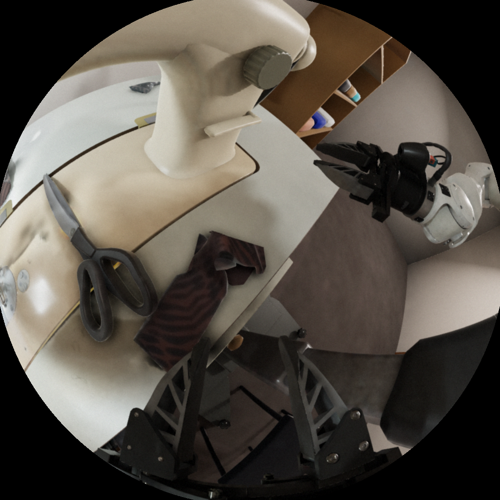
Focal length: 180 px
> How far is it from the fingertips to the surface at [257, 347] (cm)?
Roughly 40.3 cm.
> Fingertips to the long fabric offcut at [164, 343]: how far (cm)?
I'd put it at 8.2 cm.
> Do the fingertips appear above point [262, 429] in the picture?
Yes.
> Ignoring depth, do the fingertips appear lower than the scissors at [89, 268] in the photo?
Yes.
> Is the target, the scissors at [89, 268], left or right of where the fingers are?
It's left for the scissors.
